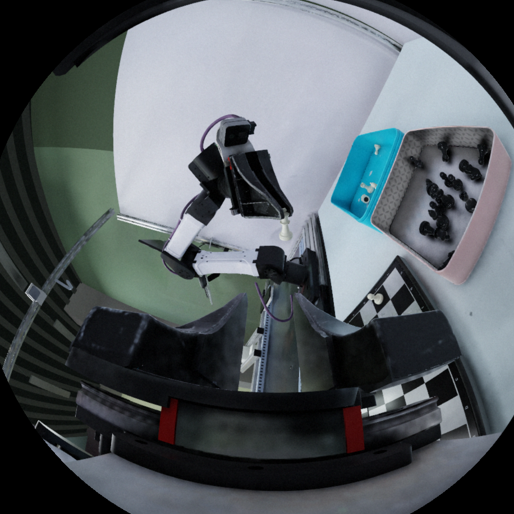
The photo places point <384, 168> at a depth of 25 cm.
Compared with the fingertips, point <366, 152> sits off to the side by 23 cm to the right.
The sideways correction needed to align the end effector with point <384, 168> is 18 cm to the right.
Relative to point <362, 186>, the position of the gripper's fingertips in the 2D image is lower.
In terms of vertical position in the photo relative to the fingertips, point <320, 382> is further down.
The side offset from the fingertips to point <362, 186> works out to 19 cm to the right.
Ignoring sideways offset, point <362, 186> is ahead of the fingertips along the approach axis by 29 cm.
